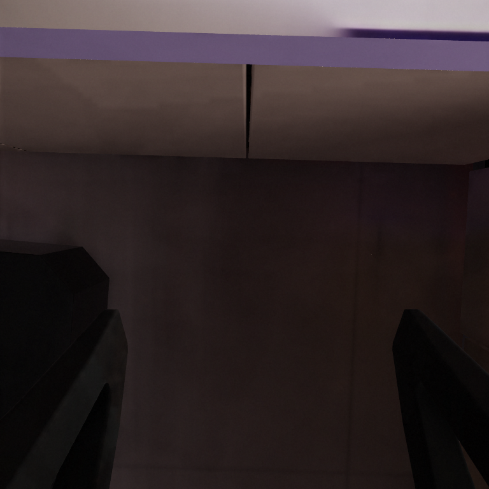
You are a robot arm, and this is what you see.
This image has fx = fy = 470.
**Is the closest approach of the TCP's axis to the spot at 244,75 within 0.03 m? Reply YES or NO.**
NO.

**Please find the distance between the spot at 389,96 and the gripper's fingertips.**
0.368 m.

**How far does the hand need to go straight ahead to be even with the spot at 106,62?**
0.281 m.

**Which way must you shift to be aligned with the spot at 106,62: left or right?**
Left.

**Compute the distance along the gripper's forward axis from the finger tips to the spot at 244,75.**
0.296 m.

